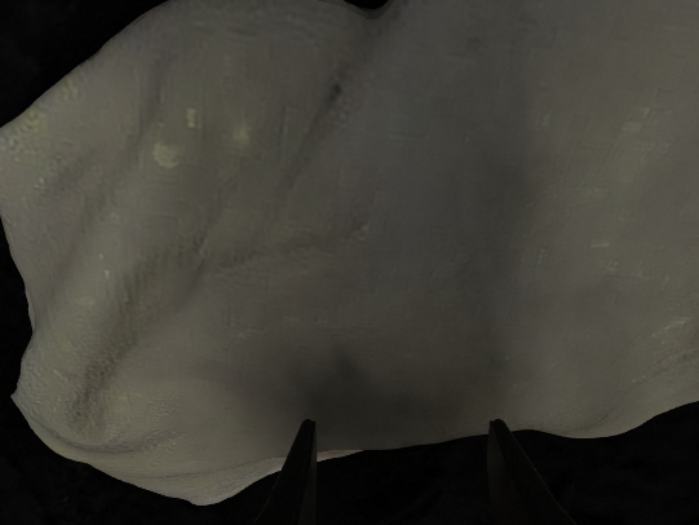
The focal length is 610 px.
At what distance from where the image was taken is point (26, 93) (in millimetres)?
170

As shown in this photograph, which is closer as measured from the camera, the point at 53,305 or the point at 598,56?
the point at 598,56

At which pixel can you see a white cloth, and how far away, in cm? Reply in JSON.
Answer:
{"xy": [273, 219], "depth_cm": 15.6}

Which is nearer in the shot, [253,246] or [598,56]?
[598,56]

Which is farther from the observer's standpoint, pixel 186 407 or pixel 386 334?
pixel 186 407

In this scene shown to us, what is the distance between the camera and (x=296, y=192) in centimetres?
15.1

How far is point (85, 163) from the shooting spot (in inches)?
6.27

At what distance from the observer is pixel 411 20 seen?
132mm

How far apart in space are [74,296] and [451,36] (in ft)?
0.411

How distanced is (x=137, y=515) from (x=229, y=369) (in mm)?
150

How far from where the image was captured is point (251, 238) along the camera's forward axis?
160 mm

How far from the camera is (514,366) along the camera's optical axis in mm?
187

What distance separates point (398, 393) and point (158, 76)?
113 mm

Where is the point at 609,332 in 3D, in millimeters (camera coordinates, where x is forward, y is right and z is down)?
(196, 84, 23)

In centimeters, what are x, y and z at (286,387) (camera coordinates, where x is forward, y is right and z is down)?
(18.7, -1.9, 3.8)

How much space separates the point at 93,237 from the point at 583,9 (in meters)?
0.135

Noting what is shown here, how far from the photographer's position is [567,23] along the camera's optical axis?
133 mm

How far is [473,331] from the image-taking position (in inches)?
6.94
